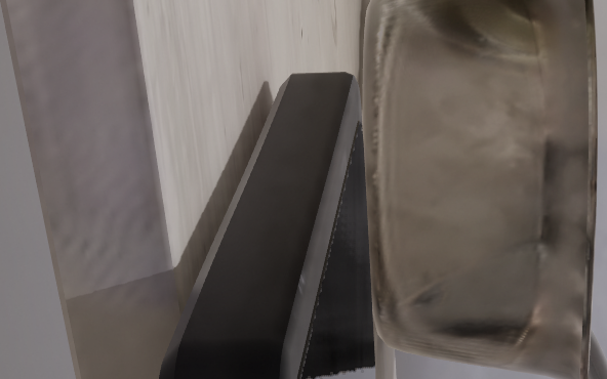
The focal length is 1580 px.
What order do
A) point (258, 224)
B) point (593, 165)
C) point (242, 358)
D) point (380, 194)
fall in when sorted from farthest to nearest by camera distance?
point (380, 194) > point (593, 165) > point (258, 224) > point (242, 358)

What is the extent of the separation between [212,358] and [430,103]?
1.372 ft

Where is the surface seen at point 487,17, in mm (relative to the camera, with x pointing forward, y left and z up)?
(616, -72, 67)

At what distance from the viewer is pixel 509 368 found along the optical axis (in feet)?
2.177

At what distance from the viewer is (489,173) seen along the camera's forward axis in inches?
23.56

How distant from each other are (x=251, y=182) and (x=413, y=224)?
35.2cm

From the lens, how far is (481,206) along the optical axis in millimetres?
602

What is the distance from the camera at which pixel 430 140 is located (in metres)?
0.605

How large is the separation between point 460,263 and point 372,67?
0.279 feet

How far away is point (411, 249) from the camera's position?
0.615m

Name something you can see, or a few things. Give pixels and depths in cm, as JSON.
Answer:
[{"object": "steel bowl", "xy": [522, 182], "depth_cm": 59.6}]

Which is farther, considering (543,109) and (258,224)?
(543,109)

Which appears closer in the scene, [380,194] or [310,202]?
[310,202]

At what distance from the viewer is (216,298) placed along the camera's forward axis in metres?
0.213

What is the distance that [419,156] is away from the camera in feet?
1.989

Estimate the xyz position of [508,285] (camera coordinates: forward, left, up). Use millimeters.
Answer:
(613, -80, -37)

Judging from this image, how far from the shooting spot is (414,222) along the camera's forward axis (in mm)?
611

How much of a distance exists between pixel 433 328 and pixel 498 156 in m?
0.083
